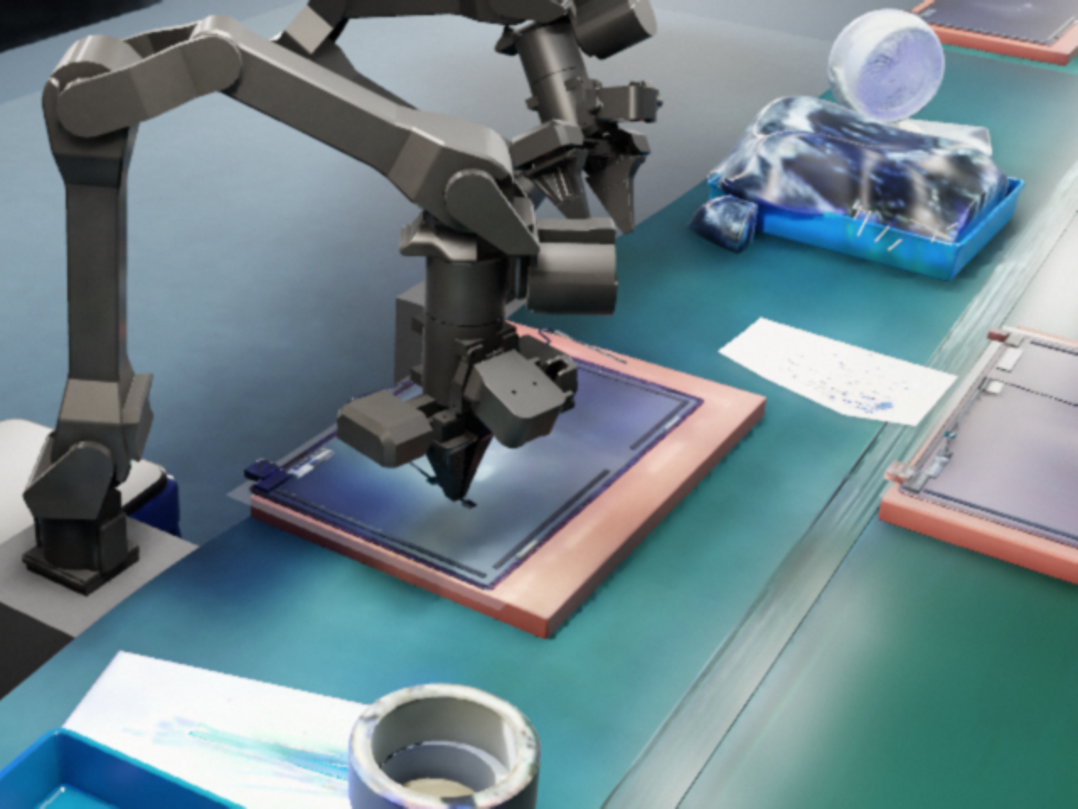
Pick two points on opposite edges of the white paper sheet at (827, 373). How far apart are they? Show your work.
True span ≈ 20.5 cm
Edges: (728, 343), (933, 405)
Span in pixels = √((933 − 728)² + (405 − 343)²) = 214 px
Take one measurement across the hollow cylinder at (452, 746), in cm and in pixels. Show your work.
True span ≈ 11.1 cm
Edges: (349, 746), (540, 746)
Span in pixels = 540 − 349 = 191 px
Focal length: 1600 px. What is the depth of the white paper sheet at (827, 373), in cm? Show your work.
Depth = focal length × true span / span in pixels = 1600 × 20.5 / 214 = 153.3 cm
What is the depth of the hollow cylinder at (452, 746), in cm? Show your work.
Depth = focal length × true span / span in pixels = 1600 × 11.1 / 191 = 93.0 cm
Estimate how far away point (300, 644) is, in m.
1.14
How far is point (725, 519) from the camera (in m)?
1.30
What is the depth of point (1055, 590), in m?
1.24
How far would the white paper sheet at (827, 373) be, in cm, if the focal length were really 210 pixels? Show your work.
Depth = focal length × true span / span in pixels = 210 × 20.5 / 214 = 20.1 cm
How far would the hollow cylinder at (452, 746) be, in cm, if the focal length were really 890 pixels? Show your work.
Depth = focal length × true span / span in pixels = 890 × 11.1 / 191 = 51.7 cm
